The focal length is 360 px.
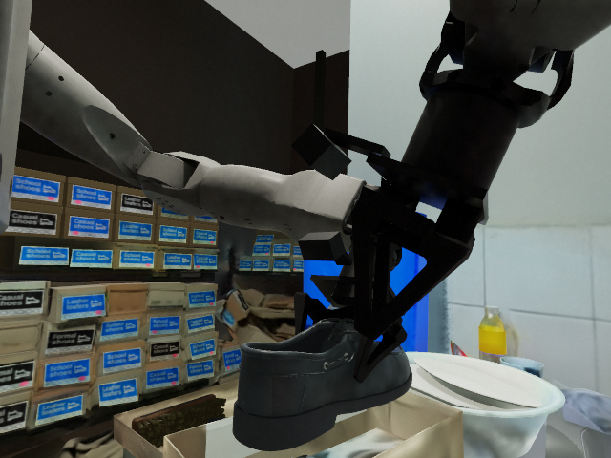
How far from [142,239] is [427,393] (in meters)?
1.192

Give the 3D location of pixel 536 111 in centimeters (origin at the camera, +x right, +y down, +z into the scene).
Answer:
(13.2, -6.7, 20.4)

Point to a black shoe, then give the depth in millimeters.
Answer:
(276, 385), 291 millimeters

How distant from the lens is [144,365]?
132.3 centimetres

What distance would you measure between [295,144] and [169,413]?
1.637 ft

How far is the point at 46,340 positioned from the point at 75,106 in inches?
33.26

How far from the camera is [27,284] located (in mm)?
1055

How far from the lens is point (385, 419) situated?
20.88 inches

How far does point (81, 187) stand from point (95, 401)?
2.326 feet

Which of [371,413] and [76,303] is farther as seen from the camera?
[76,303]

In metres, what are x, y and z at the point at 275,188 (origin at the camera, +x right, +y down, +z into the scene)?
(-0.046, -0.062, 0.546)

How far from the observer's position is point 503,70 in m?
0.208

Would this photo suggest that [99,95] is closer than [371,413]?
No

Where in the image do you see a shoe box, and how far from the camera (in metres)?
(61, 305), 1.077 metres

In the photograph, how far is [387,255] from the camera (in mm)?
267

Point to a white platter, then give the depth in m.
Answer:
[484, 389], 0.627 m

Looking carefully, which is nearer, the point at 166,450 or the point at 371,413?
the point at 166,450

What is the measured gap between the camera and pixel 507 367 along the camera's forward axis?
0.692 meters

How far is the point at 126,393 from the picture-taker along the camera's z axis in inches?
49.28

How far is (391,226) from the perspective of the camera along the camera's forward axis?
20.8 cm
